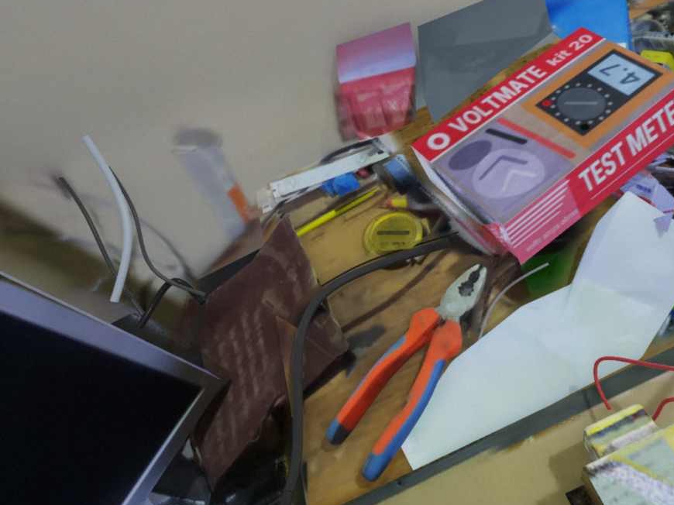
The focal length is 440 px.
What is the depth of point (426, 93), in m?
0.49
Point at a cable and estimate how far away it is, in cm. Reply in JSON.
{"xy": [293, 472], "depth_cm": 36.3}
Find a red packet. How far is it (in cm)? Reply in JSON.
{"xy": [371, 76], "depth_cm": 50.9}
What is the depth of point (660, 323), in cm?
34.9
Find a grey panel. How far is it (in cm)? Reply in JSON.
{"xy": [448, 41], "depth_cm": 49.2}
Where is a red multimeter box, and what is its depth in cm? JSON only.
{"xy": [539, 178], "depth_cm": 36.7}
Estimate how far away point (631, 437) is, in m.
0.26
